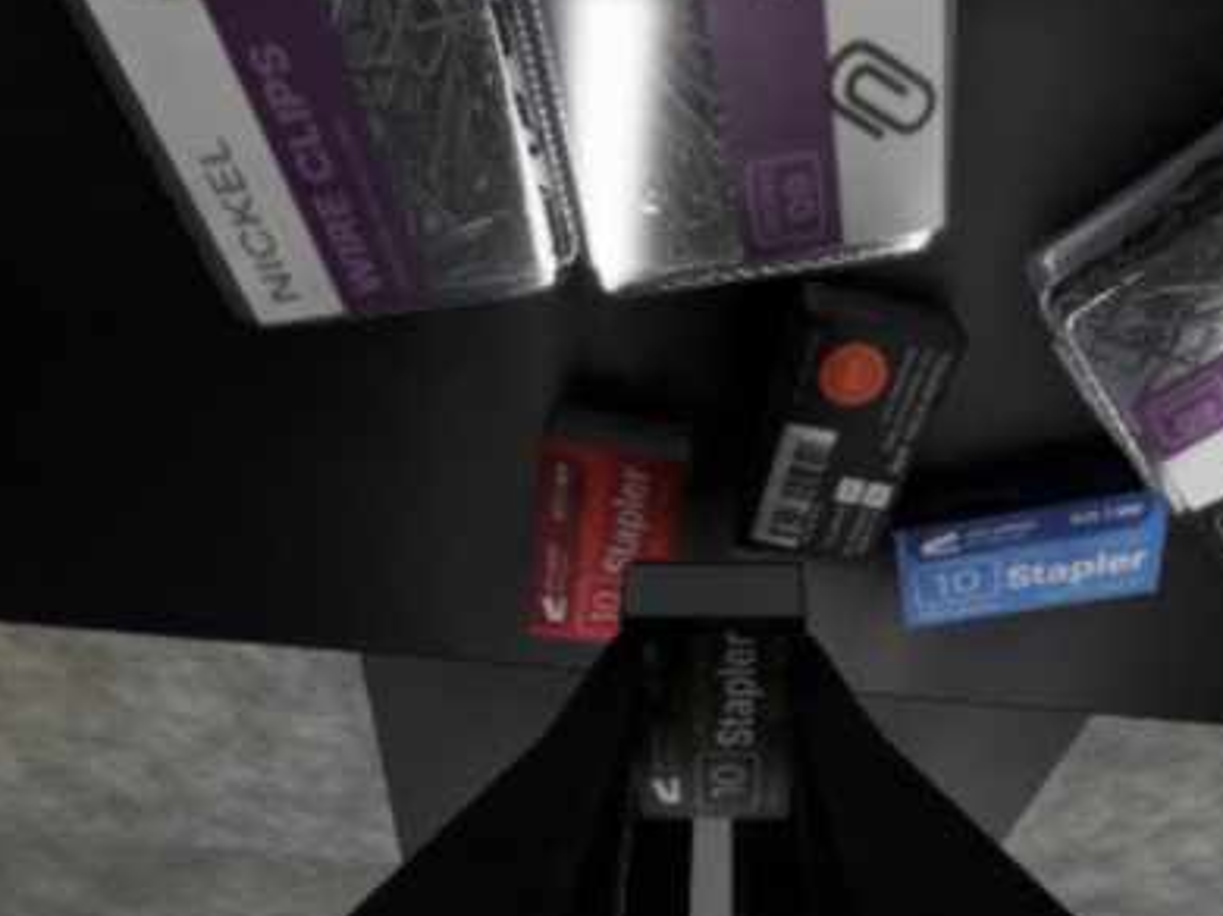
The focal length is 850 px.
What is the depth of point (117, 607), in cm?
19.8
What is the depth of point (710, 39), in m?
0.10
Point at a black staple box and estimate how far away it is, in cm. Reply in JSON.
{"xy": [719, 688], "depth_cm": 13.2}
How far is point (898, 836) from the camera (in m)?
0.09
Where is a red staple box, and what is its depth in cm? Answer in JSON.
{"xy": [613, 481], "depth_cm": 15.6}
